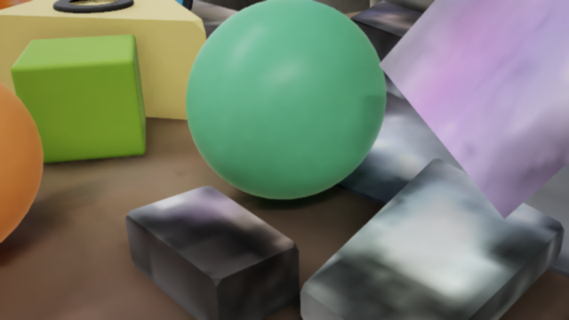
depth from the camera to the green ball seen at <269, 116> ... 195 mm.
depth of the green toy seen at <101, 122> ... 271 mm.
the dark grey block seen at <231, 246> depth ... 173 mm.
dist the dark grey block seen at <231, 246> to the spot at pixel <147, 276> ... 38 mm.
